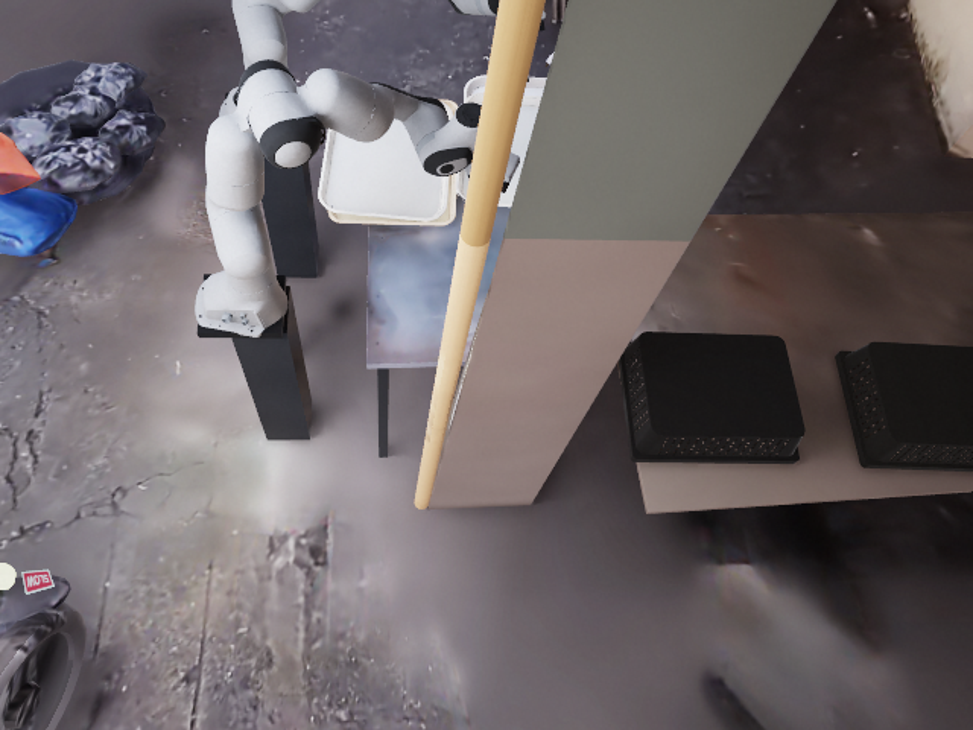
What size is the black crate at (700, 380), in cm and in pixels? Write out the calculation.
Real size ≈ 38.5 cm
Edge pixels: (623, 397), (798, 397)
Size in pixels = 798 − 623 = 175 px
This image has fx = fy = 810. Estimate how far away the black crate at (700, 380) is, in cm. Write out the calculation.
Distance = focal length × real size / size in pixels = 810 × 38.5 / 175 = 178.2 cm
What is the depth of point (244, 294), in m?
1.912
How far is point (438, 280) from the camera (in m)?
2.149
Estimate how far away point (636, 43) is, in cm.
93.6
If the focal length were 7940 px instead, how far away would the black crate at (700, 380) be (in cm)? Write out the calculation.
Distance = focal length × real size / size in pixels = 7940 × 38.5 / 175 = 1746.8 cm
